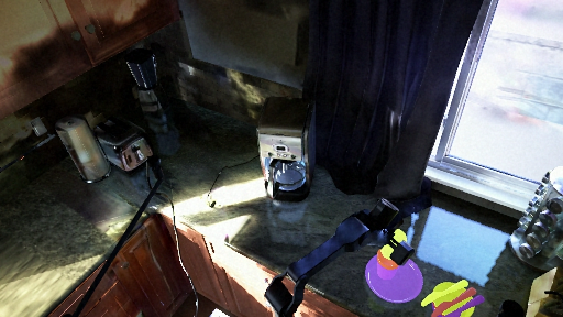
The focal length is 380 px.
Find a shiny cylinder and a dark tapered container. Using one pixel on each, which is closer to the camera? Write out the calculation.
Shiny cylinder: at (79, 146), depth ≈ 158.9 cm
Dark tapered container: at (145, 75), depth ≈ 192.3 cm
Depths: 158.9 < 192.3
Closer: shiny cylinder
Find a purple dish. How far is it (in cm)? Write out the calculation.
Location: (406, 290)
Edges: (366, 277), (423, 282)
Size in pixels = √((423 - 366)² + (282 - 277)²) = 57 px
Real size ≈ 18.3 cm
Depth = focal length · real size / size in pixels = 380 · 18.3 / 57 = 122.0 cm
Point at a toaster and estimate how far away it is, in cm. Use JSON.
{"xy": [122, 149], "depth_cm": 163.4}
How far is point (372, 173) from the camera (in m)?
1.55
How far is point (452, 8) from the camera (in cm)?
105.5
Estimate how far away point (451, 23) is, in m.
1.07
